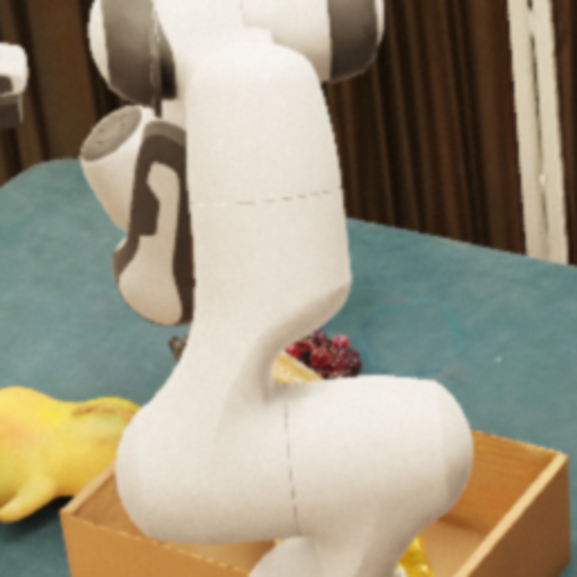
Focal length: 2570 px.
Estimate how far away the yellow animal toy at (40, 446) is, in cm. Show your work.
Real size ≈ 10.9 cm
Edge pixels: (34, 391), (47, 502)
Size in pixels = √((47 - 34)² + (502 - 391)²) = 112 px
Depth = focal length · real size / size in pixels = 2570 · 10.9 / 112 = 250.1 cm
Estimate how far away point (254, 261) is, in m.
1.796
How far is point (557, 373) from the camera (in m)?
2.530
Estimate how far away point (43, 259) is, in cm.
285.7
